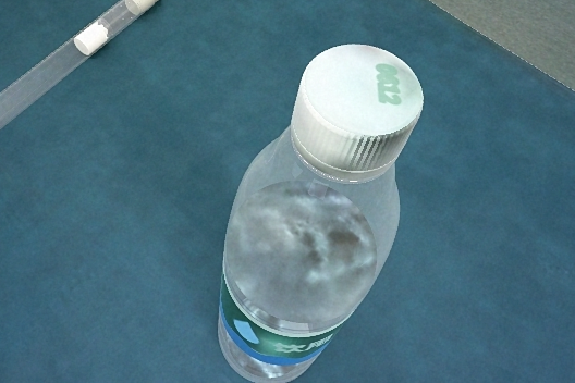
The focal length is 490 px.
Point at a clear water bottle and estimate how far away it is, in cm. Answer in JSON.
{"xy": [289, 251], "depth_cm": 15.8}
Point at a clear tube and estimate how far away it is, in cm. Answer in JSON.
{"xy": [22, 97], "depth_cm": 37.6}
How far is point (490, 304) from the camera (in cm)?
33.0
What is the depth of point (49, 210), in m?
0.347
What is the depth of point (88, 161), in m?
0.370
